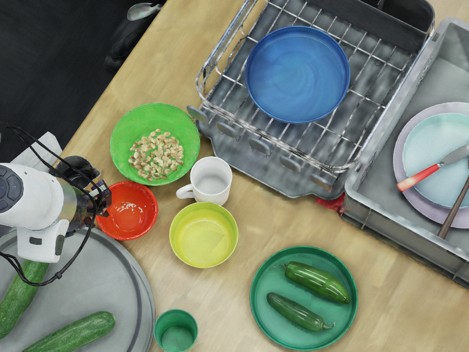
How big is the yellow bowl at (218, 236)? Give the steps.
Actual size ≈ 12.0 cm
Edge pixels: (169, 235), (238, 235)
Apparent size = 238 - 169 = 69 px
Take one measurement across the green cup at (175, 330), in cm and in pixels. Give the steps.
Actual size ≈ 7.4 cm
Edge pixels: (153, 330), (198, 330)
Apparent size = 198 - 153 = 45 px
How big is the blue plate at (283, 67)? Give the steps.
Actual size ≈ 18.5 cm
Edge pixels: (261, 110), (333, 38)
Apparent size = √((333 - 261)² + (110 - 38)²) = 102 px
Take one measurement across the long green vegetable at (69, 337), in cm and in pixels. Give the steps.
Actual size ≈ 4.5 cm
Edge pixels: (64, 326), (75, 350)
Apparent size = √((75 - 64)² + (350 - 326)²) = 26 px
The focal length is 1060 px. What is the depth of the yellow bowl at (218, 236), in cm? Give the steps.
Distance = focal length × actual size / apparent size = 1060 × 12.0 / 69 = 184.3 cm
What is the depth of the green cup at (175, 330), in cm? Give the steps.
Distance = focal length × actual size / apparent size = 1060 × 7.4 / 45 = 174.3 cm
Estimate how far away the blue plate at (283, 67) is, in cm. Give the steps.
Distance = focal length × actual size / apparent size = 1060 × 18.5 / 102 = 192.3 cm
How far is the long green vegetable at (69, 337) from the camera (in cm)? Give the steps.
Distance = focal length × actual size / apparent size = 1060 × 4.5 / 26 = 183.5 cm
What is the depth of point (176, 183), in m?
1.930
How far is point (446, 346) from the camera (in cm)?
181.4
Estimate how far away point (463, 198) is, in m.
1.897
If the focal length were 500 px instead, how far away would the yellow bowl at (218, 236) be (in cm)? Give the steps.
Distance = focal length × actual size / apparent size = 500 × 12.0 / 69 = 87.0 cm
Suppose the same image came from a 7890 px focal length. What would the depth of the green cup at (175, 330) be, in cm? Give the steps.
Distance = focal length × actual size / apparent size = 7890 × 7.4 / 45 = 1297.5 cm
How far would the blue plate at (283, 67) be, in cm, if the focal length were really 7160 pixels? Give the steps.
Distance = focal length × actual size / apparent size = 7160 × 18.5 / 102 = 1298.6 cm
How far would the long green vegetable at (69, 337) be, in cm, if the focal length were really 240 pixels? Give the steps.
Distance = focal length × actual size / apparent size = 240 × 4.5 / 26 = 41.5 cm
